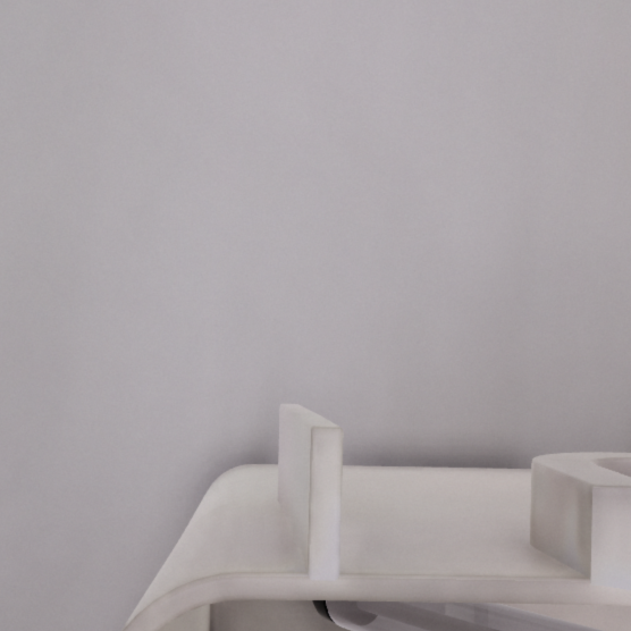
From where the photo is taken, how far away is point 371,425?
0.176m

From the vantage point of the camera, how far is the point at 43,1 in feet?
0.568

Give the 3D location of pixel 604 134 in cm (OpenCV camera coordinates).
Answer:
(4.7, -2.9, 18.0)

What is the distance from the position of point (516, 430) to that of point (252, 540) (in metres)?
0.096

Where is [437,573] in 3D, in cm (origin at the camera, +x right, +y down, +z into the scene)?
(0.8, 1.8, 7.7)

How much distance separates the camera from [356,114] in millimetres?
177

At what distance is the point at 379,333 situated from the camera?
0.579ft

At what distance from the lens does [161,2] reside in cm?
17.5

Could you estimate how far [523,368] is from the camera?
0.178m

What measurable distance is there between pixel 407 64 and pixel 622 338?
5.6 centimetres

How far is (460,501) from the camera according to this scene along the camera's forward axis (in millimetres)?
127

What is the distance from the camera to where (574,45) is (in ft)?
0.590

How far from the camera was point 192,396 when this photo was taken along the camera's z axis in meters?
0.174

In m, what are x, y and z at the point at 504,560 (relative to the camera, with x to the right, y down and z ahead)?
(0.014, 0.018, 0.084)
